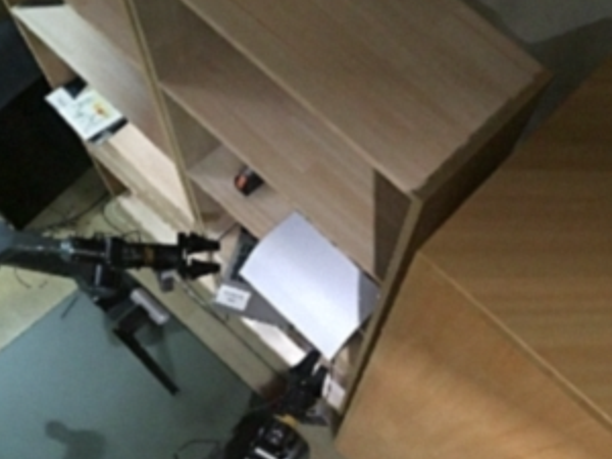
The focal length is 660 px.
Measured from the camera, the white paper at <341, 292> is 150 centimeters away.
The distance from the camera to the point at <21, 119> minus the distance to the point at <580, 74> comes out to 132 centimeters.
Looking through the camera, the point at <284, 84> is about 91 centimeters away.
Ranking the point at <211, 92> and the point at <584, 360> by depth, the farther comes out as the point at <211, 92>.
From the viewpoint of this photo, the point at <39, 213> is 279 centimeters away.
Along the camera's viewing axis, the point at <280, 427> is 144 centimeters out.
Measured in 3D, the distance from the point at <39, 213> to the white paper at <341, 292> is 169 centimeters.
